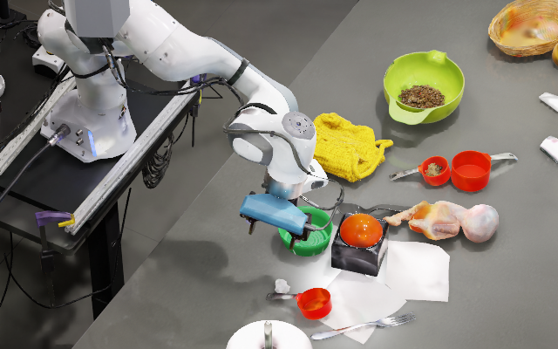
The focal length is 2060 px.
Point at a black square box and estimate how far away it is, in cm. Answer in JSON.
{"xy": [352, 246], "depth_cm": 437.4}
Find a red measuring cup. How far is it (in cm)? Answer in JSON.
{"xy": [466, 168], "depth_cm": 463.7}
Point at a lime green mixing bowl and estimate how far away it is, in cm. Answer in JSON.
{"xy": [431, 68], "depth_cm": 480.0}
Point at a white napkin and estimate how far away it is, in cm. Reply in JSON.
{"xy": [365, 298], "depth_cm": 437.7}
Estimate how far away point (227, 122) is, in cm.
419.3
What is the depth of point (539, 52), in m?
4.88
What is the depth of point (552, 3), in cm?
497.1
